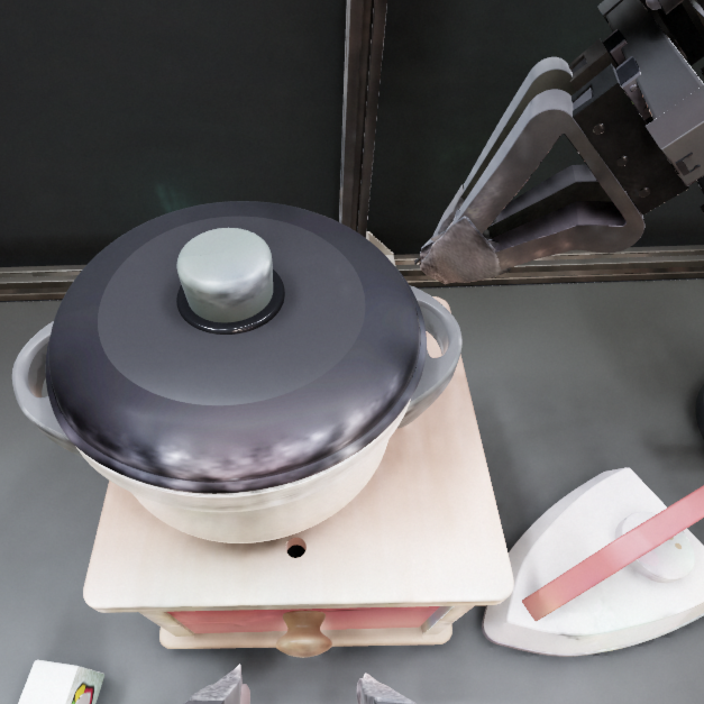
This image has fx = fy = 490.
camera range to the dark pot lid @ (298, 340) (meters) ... 0.14
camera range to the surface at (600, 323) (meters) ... 0.41
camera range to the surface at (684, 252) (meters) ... 0.45
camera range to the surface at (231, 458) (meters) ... 0.12
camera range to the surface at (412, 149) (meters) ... 0.36
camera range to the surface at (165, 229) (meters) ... 0.17
